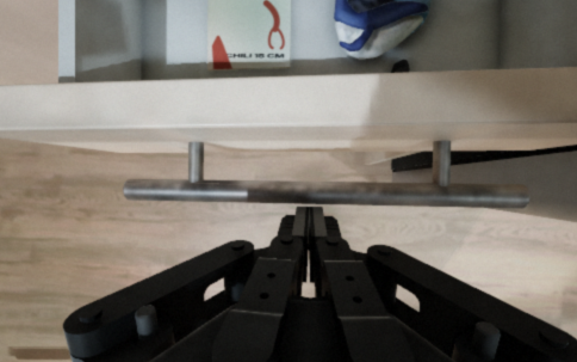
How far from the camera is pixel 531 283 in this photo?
0.867 metres

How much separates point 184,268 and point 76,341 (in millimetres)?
32

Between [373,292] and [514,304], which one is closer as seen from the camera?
[373,292]

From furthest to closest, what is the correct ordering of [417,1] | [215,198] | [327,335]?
[417,1]
[215,198]
[327,335]

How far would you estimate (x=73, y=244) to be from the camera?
99.2cm

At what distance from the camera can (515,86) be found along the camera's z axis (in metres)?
0.102

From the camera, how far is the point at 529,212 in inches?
11.95

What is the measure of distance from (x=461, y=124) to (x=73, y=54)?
0.588ft

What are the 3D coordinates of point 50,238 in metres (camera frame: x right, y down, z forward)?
(-0.810, 0.195, 0.999)

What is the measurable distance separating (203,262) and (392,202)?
95mm

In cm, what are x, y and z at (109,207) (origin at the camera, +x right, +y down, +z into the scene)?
(-59.9, 8.8, 98.0)

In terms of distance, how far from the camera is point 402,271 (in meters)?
0.094

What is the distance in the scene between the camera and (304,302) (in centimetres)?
8.2

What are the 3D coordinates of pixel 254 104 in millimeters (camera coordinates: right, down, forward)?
(-13, -28, 110)

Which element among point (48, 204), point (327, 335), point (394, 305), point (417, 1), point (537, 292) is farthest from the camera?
point (48, 204)

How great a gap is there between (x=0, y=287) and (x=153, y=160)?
70.8cm

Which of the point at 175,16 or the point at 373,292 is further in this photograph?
the point at 175,16

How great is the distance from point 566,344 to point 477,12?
19.2 cm

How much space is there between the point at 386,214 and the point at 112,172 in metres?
0.898

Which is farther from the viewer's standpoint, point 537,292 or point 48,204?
point 48,204

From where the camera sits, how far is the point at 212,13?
196 millimetres

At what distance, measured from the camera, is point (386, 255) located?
10.3 centimetres

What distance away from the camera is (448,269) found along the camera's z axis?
887 mm
